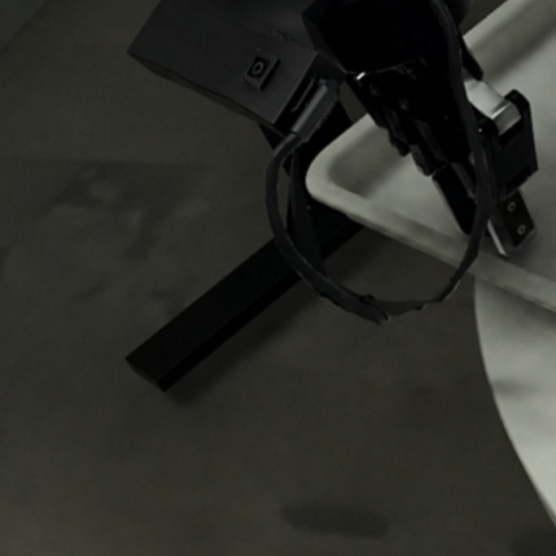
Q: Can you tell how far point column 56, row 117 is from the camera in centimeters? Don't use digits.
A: two hundred ninety-six centimetres
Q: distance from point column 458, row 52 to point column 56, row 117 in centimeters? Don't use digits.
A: two hundred twelve centimetres
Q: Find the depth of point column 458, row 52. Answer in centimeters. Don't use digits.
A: eighty-eight centimetres
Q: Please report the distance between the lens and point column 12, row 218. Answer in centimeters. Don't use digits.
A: two hundred eighty centimetres
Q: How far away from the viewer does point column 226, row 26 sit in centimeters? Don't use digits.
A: ninety centimetres
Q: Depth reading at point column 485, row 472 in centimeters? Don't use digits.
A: two hundred two centimetres
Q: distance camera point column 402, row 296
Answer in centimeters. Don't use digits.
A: two hundred twenty-nine centimetres
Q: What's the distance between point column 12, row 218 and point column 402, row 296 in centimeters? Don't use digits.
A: seventy-one centimetres
